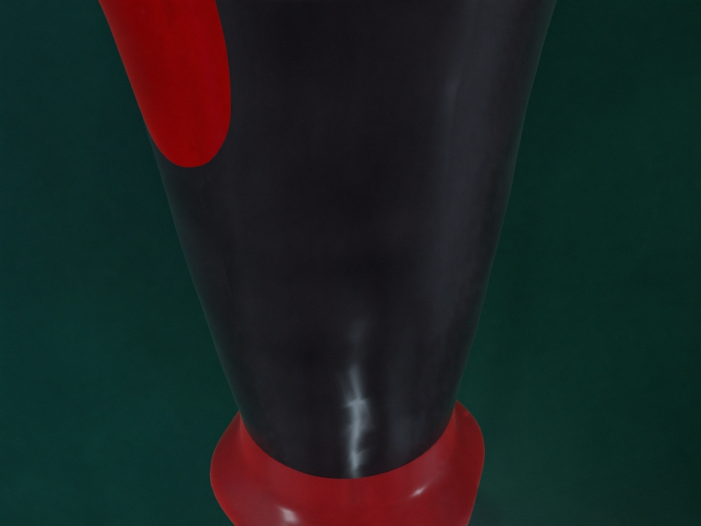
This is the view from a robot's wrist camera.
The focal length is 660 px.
Q1. How do pixel [157, 284] and pixel [584, 504] compare, which is closer to the camera?
A1. Pixel [157, 284].

Q2. Between pixel [424, 9] and pixel [589, 198], what's closest to the camera?
A2. Pixel [424, 9].

Q3. Could you estimate how far pixel [668, 298] is from the camera? No need to be exact. Write numbers in words.
A3. Thirteen centimetres.

Q4. what is distance of pixel [507, 218] to the camera
No need to be exact. Write numbers in words.
A4. Twelve centimetres.

